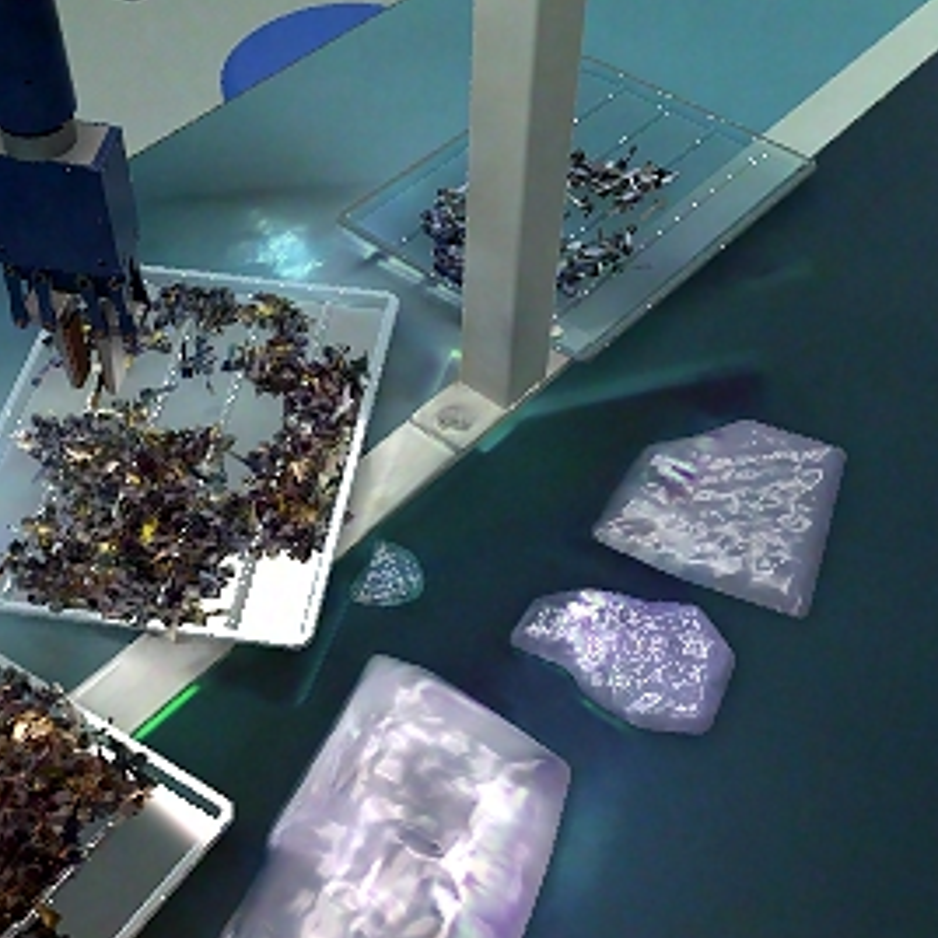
The width across the pale lavender packet seen at (768, 547) works out to 0.132 m.
distance from the light grey post seen at (512, 8) to the pale lavender packet seen at (768, 547) is roughly 0.357 m
The camera is separated from the light grey post seen at (512, 8) by 0.705 m.
